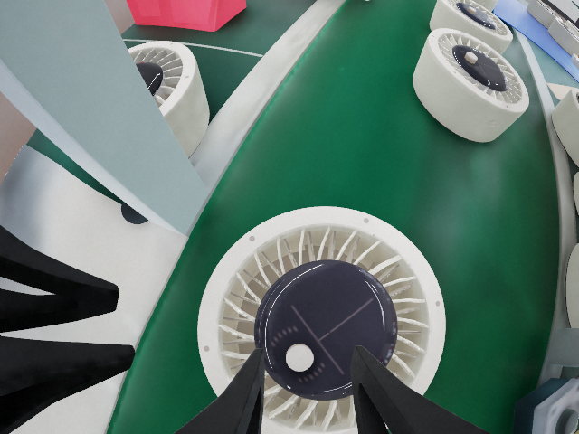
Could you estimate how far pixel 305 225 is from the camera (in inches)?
5.91

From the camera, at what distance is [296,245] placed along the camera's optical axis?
0.609 ft

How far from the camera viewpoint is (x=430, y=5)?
38.2cm

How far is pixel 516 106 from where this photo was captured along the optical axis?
195 mm

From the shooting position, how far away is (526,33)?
391mm

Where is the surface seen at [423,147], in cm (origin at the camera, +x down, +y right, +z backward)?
(-7.2, 14.0, -25.1)

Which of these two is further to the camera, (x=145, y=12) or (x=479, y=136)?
(x=145, y=12)

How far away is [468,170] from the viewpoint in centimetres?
24.3

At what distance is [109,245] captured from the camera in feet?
0.68

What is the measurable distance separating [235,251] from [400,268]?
0.10m

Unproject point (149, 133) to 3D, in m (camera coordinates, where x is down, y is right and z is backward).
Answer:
(-0.044, -0.074, -0.124)

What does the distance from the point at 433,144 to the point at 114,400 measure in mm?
399

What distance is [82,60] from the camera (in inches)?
2.61

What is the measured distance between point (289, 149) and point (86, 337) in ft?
0.86

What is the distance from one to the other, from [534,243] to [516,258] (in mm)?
42

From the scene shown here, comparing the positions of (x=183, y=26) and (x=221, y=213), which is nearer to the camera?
(x=221, y=213)

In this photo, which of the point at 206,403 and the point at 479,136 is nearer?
the point at 206,403
